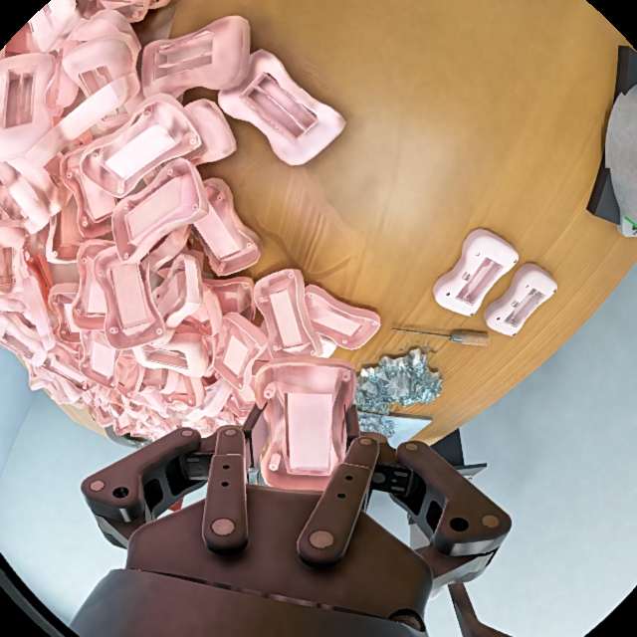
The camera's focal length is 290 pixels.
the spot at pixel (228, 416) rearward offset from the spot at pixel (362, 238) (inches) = 8.2
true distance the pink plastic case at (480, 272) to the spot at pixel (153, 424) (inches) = 24.2
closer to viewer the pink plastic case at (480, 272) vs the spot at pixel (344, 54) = spot at pixel (344, 54)
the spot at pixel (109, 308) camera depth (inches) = 7.6
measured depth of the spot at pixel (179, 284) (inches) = 8.2
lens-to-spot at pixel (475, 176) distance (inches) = 7.1
